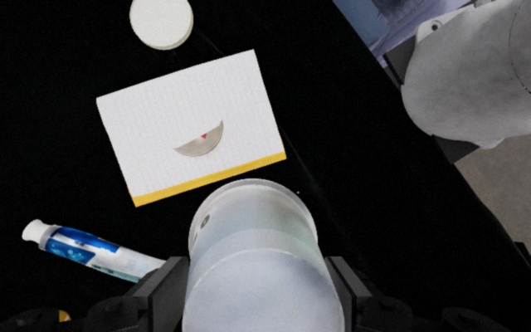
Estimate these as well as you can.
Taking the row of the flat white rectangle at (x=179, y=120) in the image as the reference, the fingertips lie below it.
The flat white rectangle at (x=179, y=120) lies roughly 11 inches from the fingertips.
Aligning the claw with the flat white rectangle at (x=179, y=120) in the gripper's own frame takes 4 inches left and 4 inches up.
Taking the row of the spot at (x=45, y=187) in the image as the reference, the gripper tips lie below it.
